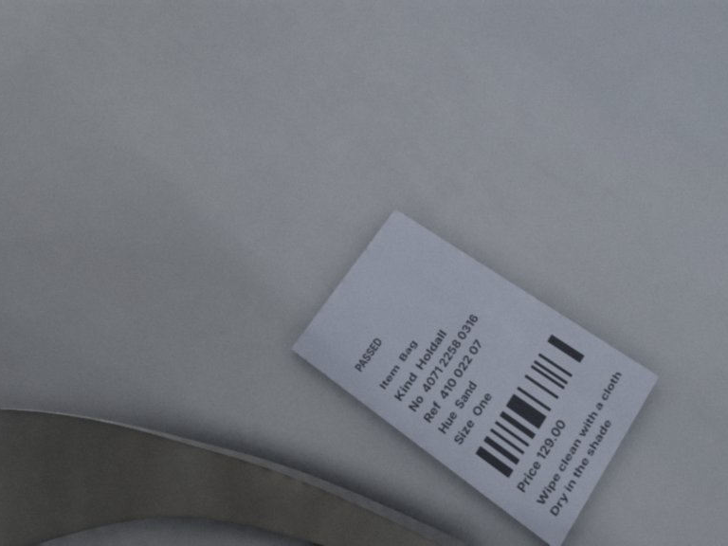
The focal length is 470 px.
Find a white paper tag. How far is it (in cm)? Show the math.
Location: (483, 391)
Edges: (349, 271), (608, 463)
Size in pixels = sqrt((608 - 349)^2 + (463 - 271)^2) = 322 px
Physical size: about 9.0 cm
Distance = focal length * physical size / size in pixels = 470 * 9.0 / 322 = 13.1 cm
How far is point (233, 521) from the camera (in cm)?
12.4
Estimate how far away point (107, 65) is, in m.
0.176
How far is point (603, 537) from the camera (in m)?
0.123
